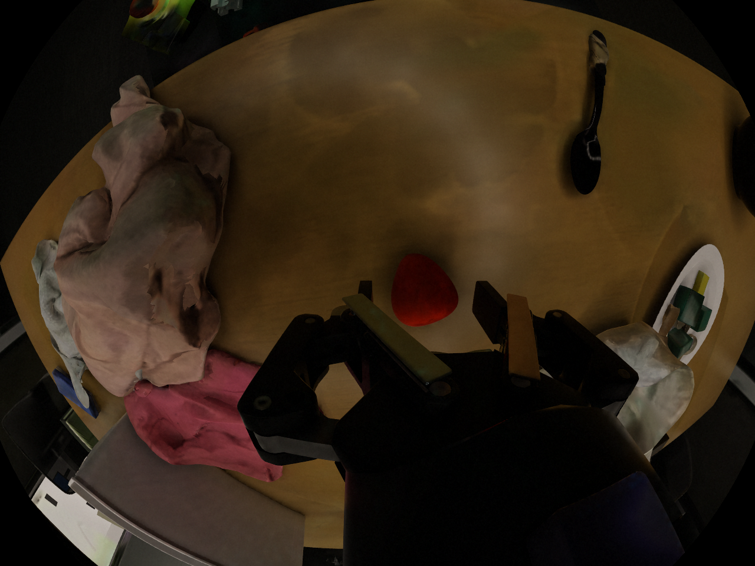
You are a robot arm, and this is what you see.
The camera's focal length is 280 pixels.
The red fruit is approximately 1.5 inches in width.
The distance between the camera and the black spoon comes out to 6.0 inches.
